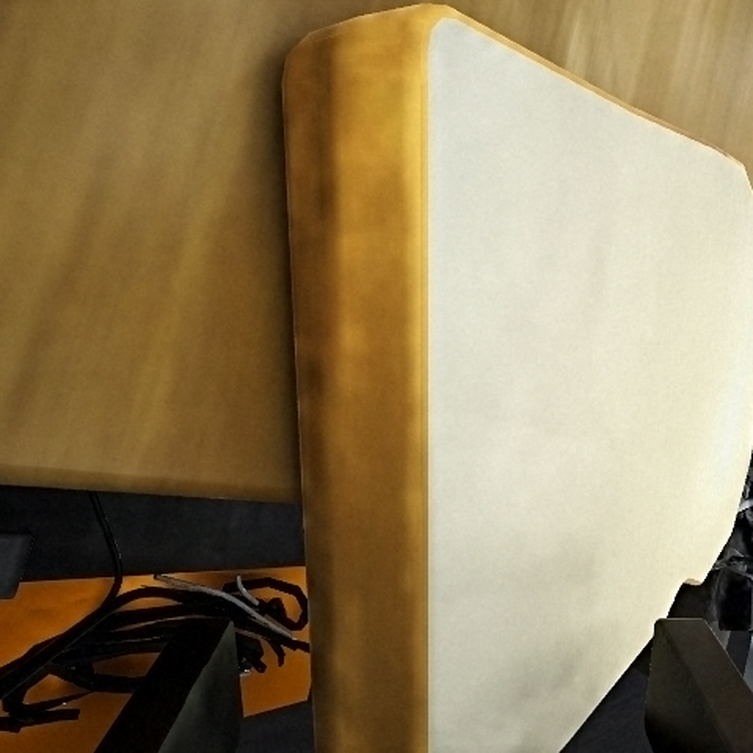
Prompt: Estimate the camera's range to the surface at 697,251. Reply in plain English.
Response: Maybe 11.1 cm.

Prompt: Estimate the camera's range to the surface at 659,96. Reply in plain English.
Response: Maybe 13.8 cm.

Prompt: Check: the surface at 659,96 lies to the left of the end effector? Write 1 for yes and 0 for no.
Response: 0

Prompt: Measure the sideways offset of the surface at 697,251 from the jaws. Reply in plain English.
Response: About 4.7 cm right.

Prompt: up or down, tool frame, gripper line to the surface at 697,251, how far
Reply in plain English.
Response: I'd say 6.4 cm up.

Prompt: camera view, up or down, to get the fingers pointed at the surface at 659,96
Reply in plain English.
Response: Up from the camera's view.

